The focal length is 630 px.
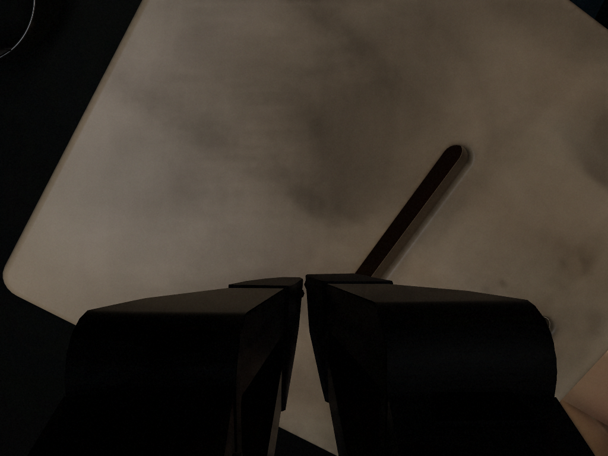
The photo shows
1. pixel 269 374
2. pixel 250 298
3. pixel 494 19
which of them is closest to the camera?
pixel 250 298

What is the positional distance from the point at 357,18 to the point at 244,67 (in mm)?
31

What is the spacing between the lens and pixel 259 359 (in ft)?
0.296

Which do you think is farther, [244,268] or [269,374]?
[244,268]

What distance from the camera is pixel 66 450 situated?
6.2 cm

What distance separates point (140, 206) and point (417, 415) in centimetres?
12.5

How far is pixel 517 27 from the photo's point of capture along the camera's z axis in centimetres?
16.1

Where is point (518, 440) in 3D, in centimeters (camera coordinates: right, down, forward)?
(2.2, 2.1, 6.4)

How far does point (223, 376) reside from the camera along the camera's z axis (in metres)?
0.071

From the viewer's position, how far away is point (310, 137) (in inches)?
6.69

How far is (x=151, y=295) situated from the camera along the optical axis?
0.611ft

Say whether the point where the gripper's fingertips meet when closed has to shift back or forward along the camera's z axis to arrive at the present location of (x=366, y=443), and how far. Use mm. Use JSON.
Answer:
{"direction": "back", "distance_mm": 45}

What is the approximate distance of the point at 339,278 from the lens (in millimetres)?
124

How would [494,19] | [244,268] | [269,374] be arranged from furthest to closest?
1. [244,268]
2. [494,19]
3. [269,374]

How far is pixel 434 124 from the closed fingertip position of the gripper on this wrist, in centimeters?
5.7

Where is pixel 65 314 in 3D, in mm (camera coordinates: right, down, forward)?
(-71, 26, 188)

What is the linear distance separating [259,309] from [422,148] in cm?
9.8

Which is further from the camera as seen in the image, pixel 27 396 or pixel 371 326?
pixel 27 396

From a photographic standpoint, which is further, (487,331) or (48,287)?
(48,287)

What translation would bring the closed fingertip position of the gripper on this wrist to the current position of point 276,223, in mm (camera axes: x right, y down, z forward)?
(-8, -15, 29)

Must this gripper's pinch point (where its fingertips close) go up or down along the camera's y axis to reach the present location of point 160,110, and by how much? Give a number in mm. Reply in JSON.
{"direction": "up", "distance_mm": 44}

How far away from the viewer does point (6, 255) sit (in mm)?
297

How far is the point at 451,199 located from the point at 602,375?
190 millimetres

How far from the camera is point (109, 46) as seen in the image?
0.263 m

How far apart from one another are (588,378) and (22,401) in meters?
0.287

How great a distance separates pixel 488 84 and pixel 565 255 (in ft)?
0.186

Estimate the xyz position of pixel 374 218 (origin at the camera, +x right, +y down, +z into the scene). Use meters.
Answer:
(0.020, -0.003, 0.179)
